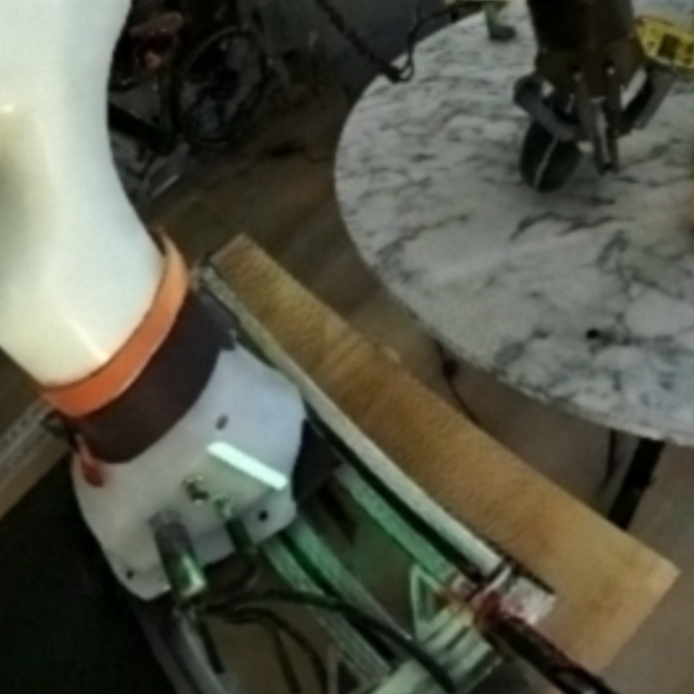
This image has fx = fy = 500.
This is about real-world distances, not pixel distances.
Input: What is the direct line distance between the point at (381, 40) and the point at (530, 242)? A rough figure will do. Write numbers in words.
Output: One hundred seventeen centimetres.
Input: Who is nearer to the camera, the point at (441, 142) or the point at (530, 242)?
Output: The point at (530, 242).
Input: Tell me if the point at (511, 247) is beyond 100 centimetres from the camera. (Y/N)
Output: N.
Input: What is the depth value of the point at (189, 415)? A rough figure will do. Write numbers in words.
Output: Twenty-nine centimetres.
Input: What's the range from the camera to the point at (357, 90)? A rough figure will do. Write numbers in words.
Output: One hundred thirty-one centimetres.
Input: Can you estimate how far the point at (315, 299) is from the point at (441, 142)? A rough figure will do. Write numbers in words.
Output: Twenty-five centimetres.
